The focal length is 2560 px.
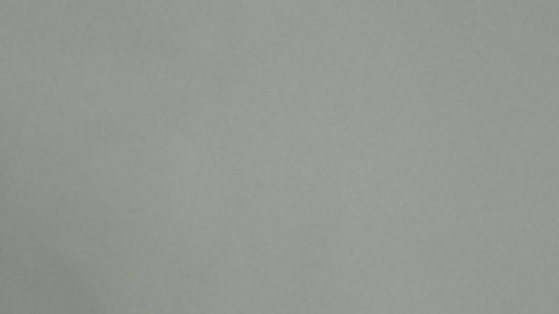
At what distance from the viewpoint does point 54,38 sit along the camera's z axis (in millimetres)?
1028

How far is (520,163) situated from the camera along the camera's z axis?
3.423 feet

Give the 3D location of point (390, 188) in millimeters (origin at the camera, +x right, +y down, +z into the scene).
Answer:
(44, 13, 1032)

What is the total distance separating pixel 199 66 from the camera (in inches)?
40.70

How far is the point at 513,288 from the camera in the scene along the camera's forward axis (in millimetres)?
1029

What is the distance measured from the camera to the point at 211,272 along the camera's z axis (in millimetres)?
1012

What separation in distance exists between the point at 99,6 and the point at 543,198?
0.643 feet

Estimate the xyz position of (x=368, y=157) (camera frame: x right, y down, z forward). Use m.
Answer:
(0.036, 0.000, 1.034)

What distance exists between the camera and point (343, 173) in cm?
103.1

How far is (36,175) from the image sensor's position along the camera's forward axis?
101.2 centimetres

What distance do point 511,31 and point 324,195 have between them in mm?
107

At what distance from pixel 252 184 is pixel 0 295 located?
0.110m

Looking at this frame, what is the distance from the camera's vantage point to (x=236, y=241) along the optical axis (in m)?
1.017

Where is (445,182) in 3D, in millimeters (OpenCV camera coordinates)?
(67, 10, 1036)

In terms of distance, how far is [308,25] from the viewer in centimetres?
104.6
